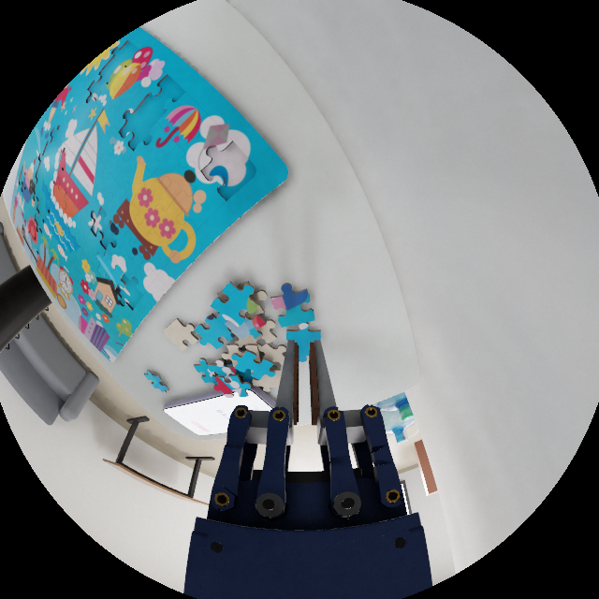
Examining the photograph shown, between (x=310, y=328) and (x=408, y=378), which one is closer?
(x=310, y=328)

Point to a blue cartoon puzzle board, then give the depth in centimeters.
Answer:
(142,130), 9.0 centimeters

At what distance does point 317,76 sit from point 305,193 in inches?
2.82

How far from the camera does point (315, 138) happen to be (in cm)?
10.6

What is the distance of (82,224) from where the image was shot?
0.116 m

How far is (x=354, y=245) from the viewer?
140 mm

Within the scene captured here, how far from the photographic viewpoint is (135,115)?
0.082 meters

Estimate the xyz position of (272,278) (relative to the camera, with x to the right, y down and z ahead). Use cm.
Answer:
(-1.9, -1.5, 15.2)

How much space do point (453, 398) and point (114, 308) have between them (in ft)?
0.953

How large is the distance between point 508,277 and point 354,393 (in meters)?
0.216

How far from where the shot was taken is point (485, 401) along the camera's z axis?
0.195 feet

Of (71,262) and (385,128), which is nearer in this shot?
(385,128)

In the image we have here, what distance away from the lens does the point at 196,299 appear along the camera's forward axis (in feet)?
0.526

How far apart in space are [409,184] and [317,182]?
0.071 meters

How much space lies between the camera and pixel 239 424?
8.6 centimetres

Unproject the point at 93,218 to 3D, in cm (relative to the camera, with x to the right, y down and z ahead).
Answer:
(-17.5, -6.9, 11.6)

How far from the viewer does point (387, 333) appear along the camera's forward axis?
17.7 cm

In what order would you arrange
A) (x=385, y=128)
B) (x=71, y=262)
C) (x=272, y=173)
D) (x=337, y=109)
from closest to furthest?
(x=385, y=128)
(x=337, y=109)
(x=272, y=173)
(x=71, y=262)
